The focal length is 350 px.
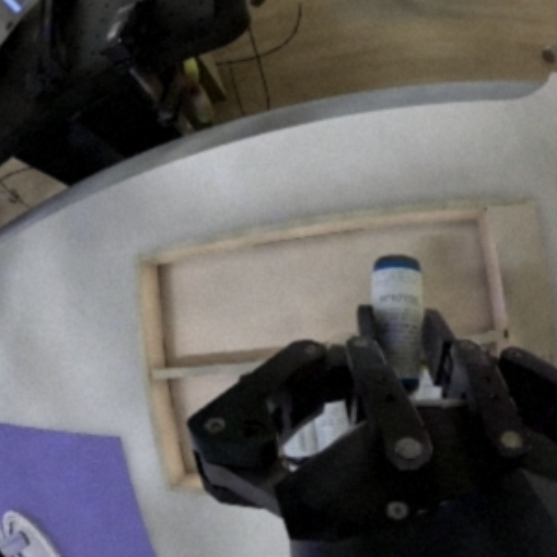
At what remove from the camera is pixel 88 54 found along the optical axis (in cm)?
27.8

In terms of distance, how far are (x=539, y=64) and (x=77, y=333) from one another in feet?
5.009

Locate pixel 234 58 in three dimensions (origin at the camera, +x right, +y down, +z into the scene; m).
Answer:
(-0.194, -0.829, 1.155)

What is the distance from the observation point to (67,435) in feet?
0.927

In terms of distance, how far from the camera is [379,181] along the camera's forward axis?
24.1cm

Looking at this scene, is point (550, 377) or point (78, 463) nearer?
point (550, 377)

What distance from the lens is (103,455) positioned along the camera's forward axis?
0.884 ft

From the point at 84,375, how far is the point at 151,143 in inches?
30.02

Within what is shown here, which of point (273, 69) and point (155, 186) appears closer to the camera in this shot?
point (155, 186)

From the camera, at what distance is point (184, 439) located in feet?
0.820

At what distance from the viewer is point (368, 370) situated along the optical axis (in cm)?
9.7

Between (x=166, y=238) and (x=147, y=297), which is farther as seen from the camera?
(x=166, y=238)

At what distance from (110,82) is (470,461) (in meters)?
0.387

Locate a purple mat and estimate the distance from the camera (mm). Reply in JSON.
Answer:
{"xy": [23, 474], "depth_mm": 301}

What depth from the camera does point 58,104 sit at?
287mm

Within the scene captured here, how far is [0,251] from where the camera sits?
34.2 cm

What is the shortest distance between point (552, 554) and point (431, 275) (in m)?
0.216

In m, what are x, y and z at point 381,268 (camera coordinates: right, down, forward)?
(0.047, -0.005, 0.158)
